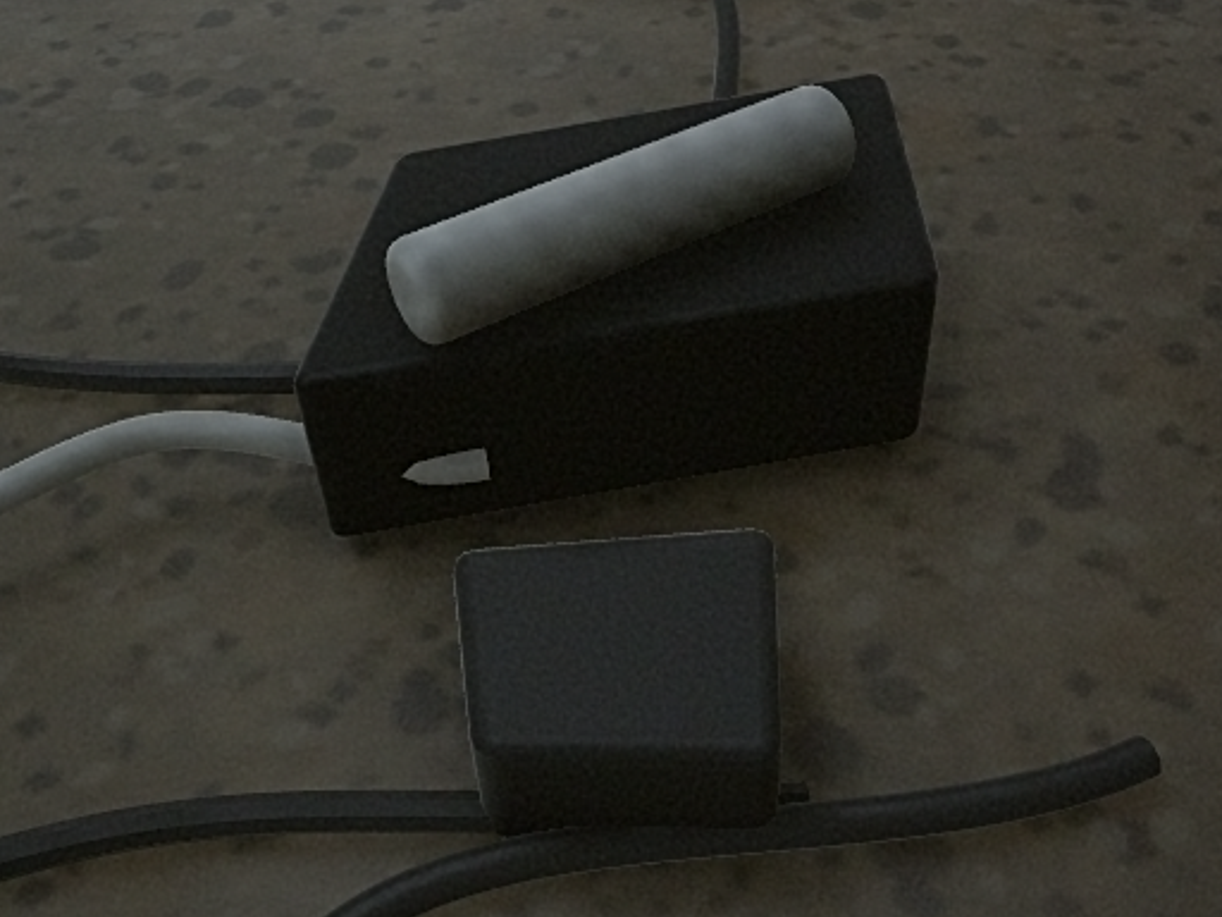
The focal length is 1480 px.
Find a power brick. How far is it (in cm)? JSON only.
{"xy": [628, 259], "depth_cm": 23.0}
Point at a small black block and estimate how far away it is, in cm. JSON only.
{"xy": [655, 677], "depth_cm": 19.4}
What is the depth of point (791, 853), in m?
0.20
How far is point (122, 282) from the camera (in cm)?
30.2
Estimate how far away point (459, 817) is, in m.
0.20
